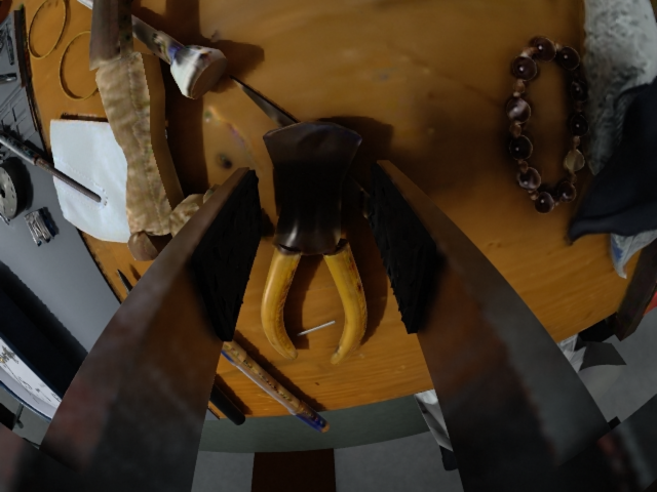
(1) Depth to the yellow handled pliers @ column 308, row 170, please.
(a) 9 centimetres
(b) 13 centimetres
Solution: a
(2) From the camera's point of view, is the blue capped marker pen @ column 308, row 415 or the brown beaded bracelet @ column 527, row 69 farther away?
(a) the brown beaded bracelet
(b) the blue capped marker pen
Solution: b
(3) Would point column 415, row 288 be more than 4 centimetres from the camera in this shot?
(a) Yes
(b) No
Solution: a
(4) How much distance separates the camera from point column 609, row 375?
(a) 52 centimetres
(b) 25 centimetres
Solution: b
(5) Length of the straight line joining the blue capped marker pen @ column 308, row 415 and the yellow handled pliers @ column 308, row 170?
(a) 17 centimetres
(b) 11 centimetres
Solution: a
